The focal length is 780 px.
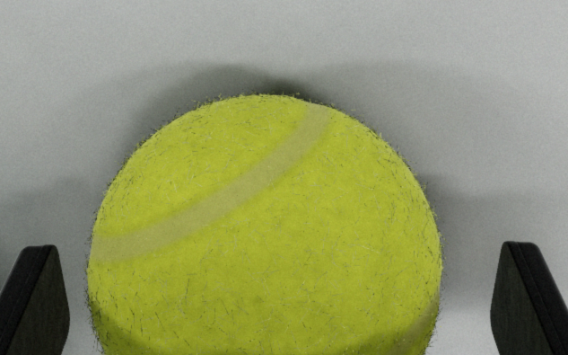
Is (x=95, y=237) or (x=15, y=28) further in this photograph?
(x=15, y=28)

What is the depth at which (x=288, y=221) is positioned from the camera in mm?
121

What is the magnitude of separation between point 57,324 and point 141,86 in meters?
0.053

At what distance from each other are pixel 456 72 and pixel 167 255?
0.079 meters

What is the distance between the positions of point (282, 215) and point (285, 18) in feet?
0.183

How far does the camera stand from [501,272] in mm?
151

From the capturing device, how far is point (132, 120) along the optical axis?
174 mm

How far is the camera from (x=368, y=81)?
168mm

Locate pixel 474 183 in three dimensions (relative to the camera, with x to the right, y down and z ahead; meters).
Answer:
(0.044, 0.001, 0.181)

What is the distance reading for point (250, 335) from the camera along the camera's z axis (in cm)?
11.9

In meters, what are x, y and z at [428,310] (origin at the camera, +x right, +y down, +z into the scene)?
(0.025, 0.023, 0.136)

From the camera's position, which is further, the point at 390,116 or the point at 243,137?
the point at 390,116

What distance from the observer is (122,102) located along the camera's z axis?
0.171 meters

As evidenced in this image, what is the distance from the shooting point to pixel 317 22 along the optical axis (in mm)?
162

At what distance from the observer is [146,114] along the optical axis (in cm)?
17.3

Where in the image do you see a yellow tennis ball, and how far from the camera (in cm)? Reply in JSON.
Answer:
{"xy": [211, 273], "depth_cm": 12.0}

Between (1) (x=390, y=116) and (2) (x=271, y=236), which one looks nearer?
(2) (x=271, y=236)

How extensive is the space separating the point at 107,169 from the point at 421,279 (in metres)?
0.083
